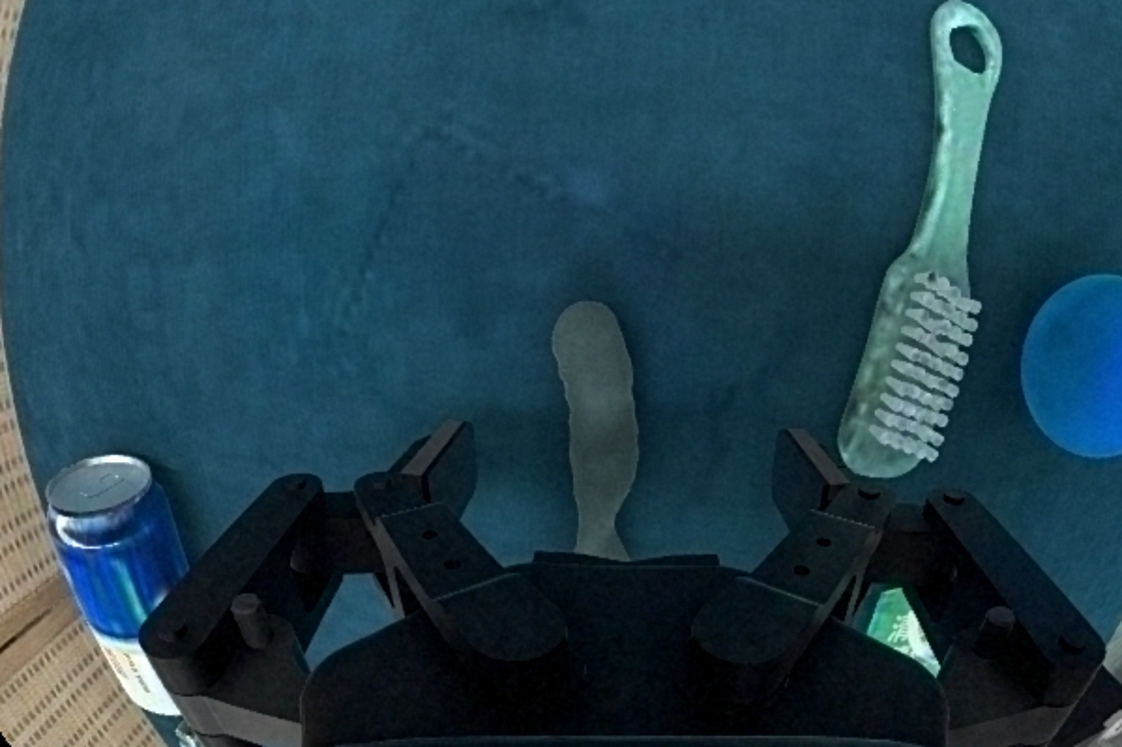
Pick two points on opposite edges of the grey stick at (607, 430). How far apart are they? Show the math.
True size ≈ 2.0 cm
Edges: (571, 434), (638, 428)
Size in the image = √((638 - 571)² + (434 - 428)²) = 67 px
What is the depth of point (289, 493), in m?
0.085
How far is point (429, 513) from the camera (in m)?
0.078
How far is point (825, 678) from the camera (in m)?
0.051
